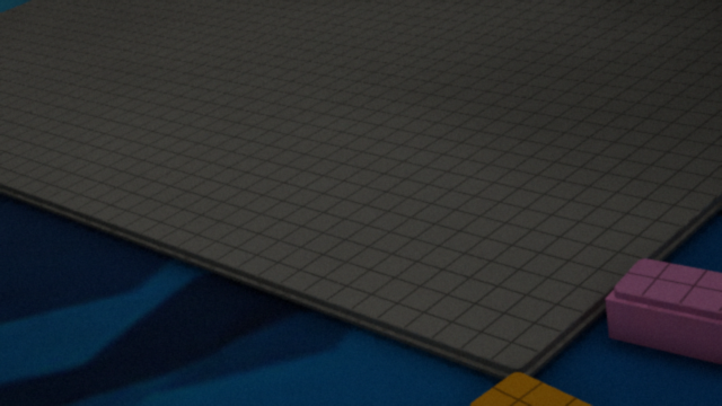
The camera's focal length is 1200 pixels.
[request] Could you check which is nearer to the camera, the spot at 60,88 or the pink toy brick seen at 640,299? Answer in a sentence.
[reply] Of the two, the spot at 60,88 and the pink toy brick seen at 640,299, the one nearest the camera is the pink toy brick seen at 640,299.
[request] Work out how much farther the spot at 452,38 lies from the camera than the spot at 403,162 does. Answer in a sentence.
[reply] Seen from the camera, the spot at 452,38 lies further off than the spot at 403,162 by about 0.082m.
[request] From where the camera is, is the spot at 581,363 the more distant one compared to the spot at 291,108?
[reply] No.
